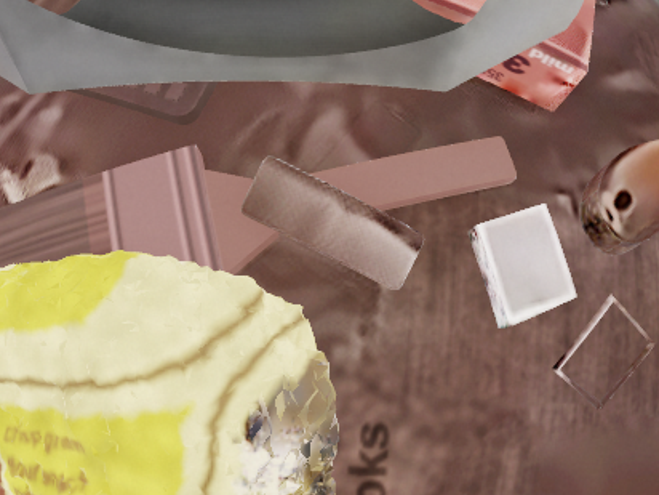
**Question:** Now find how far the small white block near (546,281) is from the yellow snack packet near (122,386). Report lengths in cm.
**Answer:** 16.8 cm.

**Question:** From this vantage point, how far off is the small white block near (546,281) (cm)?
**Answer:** 19.2 cm.

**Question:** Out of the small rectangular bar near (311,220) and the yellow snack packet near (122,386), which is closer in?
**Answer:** The yellow snack packet.

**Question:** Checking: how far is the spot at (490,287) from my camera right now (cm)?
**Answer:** 20.0 cm.

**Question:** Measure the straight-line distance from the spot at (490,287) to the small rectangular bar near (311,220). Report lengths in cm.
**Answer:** 8.1 cm.

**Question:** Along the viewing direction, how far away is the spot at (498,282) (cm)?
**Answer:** 19.2 cm.

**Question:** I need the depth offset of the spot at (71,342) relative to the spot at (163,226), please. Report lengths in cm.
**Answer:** -5.7 cm.

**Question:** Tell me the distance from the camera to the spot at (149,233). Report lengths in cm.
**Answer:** 19.4 cm.

